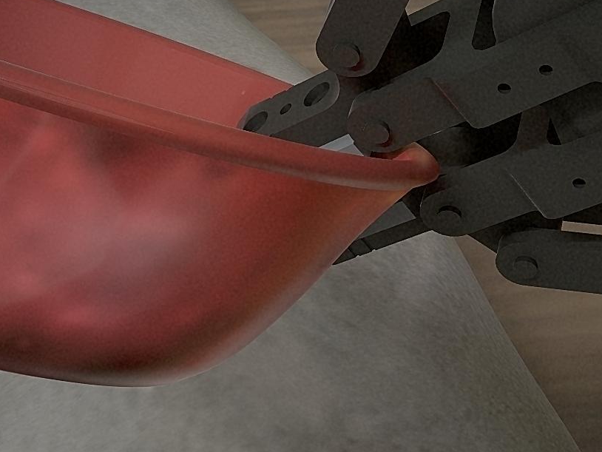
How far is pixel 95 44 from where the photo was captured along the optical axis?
1.478ft

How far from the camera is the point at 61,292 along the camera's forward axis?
32.7cm

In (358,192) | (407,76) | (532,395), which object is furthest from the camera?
(532,395)

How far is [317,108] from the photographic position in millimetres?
395

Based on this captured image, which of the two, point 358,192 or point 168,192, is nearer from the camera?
point 168,192

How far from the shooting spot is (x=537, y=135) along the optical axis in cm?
38.7

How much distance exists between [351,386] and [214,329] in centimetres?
20.9

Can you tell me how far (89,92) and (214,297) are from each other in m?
0.052

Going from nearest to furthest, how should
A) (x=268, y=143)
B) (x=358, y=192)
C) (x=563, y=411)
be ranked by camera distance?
(x=268, y=143)
(x=358, y=192)
(x=563, y=411)

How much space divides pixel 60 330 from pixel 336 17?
0.263ft

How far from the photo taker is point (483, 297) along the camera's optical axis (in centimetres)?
62.1

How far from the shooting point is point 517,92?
36.6 centimetres

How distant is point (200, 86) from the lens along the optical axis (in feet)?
1.458

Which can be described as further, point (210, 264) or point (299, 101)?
point (299, 101)

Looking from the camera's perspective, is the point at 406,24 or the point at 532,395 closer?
the point at 406,24

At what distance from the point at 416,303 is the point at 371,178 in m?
0.249

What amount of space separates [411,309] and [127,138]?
0.917 ft

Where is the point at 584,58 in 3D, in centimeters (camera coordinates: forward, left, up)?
(35.5, -4.9, 2.9)

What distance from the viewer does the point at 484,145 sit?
406 mm

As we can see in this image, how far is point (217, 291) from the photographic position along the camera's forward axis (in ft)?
1.116

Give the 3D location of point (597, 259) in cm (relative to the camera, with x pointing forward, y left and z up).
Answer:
(39.8, -5.8, -0.6)

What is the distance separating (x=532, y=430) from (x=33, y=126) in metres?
0.307

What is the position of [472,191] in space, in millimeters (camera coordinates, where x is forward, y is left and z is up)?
(392, -33, 7)
